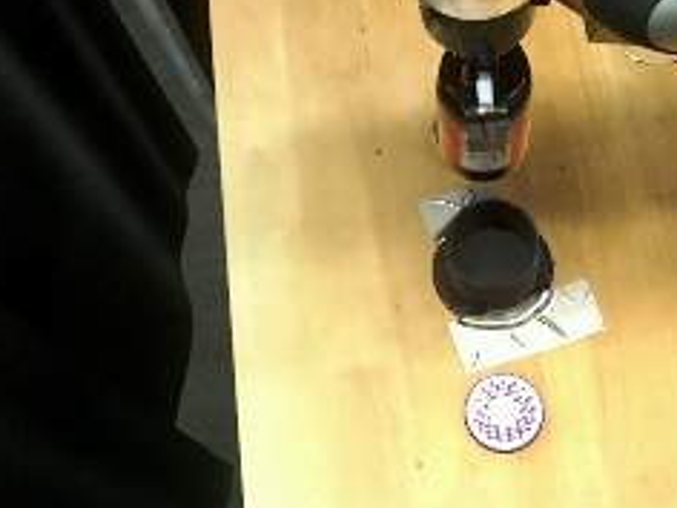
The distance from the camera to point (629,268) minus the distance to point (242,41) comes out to -5.3 inches.
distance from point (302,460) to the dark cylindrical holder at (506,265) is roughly 9.6 inches
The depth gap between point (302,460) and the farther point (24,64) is 16.3 inches.
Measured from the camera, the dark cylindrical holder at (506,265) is 35.4 inches away.
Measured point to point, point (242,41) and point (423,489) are 18.5 inches apart.
